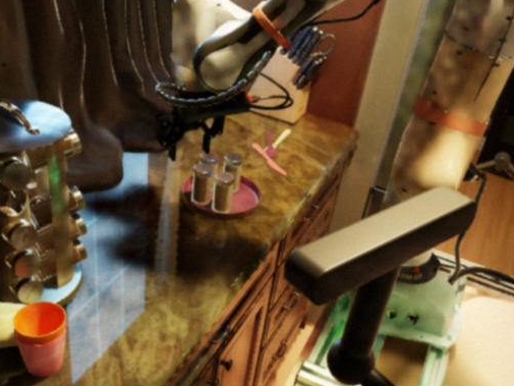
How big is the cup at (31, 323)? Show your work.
Physical size ~ 7.6 cm
Edge pixels: (13, 323), (64, 323)
Apparent size = 64 - 13 = 51 px
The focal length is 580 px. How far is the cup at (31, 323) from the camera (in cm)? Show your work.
Depth = focal length * physical size / apparent size = 580 * 7.6 / 51 = 86.4 cm
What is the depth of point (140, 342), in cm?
101.6
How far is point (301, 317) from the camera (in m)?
2.190
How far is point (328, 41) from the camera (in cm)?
176.5
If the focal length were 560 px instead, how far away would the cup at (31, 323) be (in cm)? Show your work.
Depth = focal length * physical size / apparent size = 560 * 7.6 / 51 = 83.5 cm
